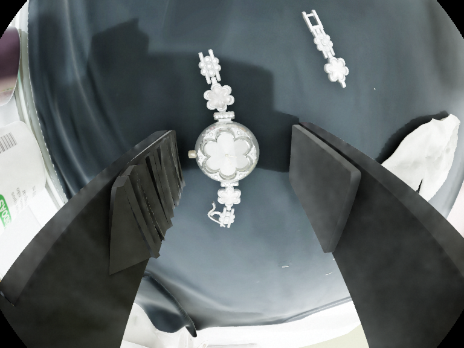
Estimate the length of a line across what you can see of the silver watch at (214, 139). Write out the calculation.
Real span ~ 2.4 cm
Edge pixels: (195, 146), (248, 128)
Apparent span = sqrt((248 - 195)**2 + (146 - 128)**2) = 56 px
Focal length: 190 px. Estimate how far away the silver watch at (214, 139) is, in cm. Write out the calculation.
Distance = focal length * real span / apparent span = 190 * 2.4 / 56 = 8.1 cm
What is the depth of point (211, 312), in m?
0.18
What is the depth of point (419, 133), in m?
0.07
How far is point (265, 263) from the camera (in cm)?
12.9
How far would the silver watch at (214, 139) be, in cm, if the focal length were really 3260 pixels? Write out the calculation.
Distance = focal length * real span / apparent span = 3260 * 2.4 / 56 = 139.7 cm
